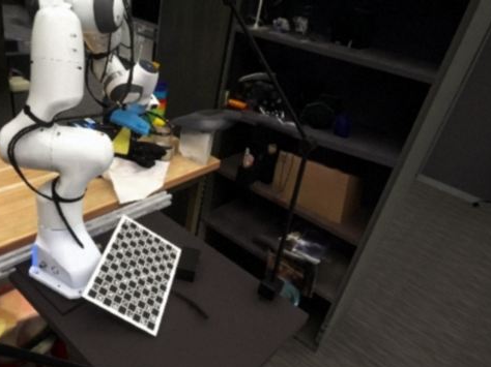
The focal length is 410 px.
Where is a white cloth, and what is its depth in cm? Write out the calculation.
Location: (149, 181)
Edge pixels: (106, 179), (162, 183)
Size in the image = √((162 - 106)² + (183 - 179)²) = 56 px
Real size ≈ 20.8 cm
Depth = focal length × real size / size in the image = 410 × 20.8 / 56 = 152.3 cm
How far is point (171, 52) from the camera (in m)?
2.158
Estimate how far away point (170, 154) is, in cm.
175.9
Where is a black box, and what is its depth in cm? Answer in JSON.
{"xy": [183, 264], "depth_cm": 114.3}
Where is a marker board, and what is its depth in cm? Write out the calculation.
Location: (147, 281)
Edge pixels: (101, 256), (168, 291)
Size in the image = √((168 - 101)² + (291 - 256)²) = 76 px
Real size ≈ 19.9 cm
Depth = focal length × real size / size in the image = 410 × 19.9 / 76 = 107.4 cm
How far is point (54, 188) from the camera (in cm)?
95.1
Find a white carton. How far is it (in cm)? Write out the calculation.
Location: (195, 143)
Edge pixels: (179, 143), (211, 149)
Size in the image = √((211 - 179)² + (149 - 143)²) = 33 px
Real size ≈ 14.9 cm
Depth = focal length × real size / size in the image = 410 × 14.9 / 33 = 185.1 cm
